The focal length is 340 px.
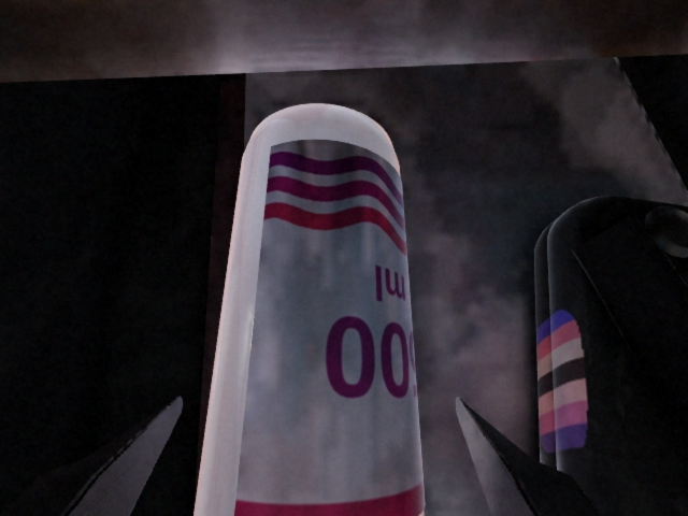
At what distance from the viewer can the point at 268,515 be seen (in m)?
0.071

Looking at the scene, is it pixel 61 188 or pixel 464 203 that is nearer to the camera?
pixel 61 188

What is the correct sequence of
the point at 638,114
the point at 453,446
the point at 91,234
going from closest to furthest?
the point at 453,446
the point at 91,234
the point at 638,114

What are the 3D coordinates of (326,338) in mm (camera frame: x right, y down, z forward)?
(-4, 20, 84)

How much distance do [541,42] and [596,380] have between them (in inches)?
4.17

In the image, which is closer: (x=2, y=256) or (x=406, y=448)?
(x=406, y=448)

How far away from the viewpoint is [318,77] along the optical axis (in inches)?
7.84

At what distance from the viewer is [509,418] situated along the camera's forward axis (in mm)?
133

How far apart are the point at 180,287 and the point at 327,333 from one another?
10.7cm

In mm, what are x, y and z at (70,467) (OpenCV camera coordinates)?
(-57, 43, 71)

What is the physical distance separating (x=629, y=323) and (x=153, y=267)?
0.624 ft

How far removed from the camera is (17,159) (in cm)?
11.5

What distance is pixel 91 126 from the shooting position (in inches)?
6.11

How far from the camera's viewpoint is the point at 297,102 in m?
0.192

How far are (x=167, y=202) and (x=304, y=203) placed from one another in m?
0.116

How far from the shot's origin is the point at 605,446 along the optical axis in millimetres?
99

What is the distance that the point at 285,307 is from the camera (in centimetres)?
8.7

